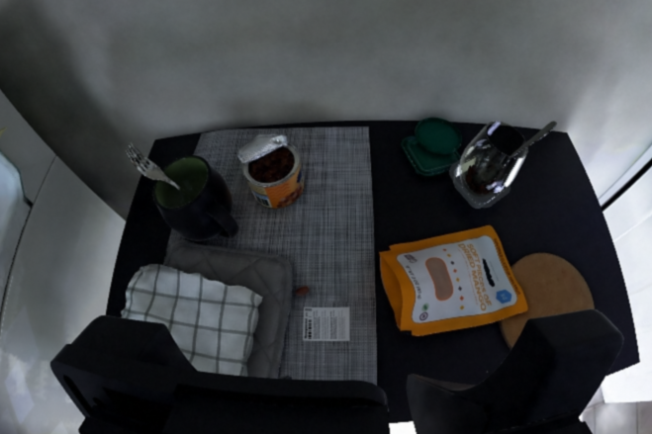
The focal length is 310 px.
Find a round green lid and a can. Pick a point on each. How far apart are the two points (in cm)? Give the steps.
Round green lid: at (434, 129), depth ~ 53.6 cm
Can: at (287, 196), depth ~ 45.3 cm
Offset across the image ~ 27.8 cm
Depth offset = 53.6 - 45.3 = 8.3 cm
Distance = sqrt(offset across the image**2 + depth offset**2) = sqrt(27.8**2 + 8.3**2) = 29.0 cm
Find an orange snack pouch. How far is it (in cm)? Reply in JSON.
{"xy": [442, 297], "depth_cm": 37.3}
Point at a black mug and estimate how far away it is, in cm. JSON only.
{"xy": [194, 174], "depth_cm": 43.0}
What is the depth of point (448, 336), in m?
0.388
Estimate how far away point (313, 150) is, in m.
0.523
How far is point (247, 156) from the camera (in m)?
0.434
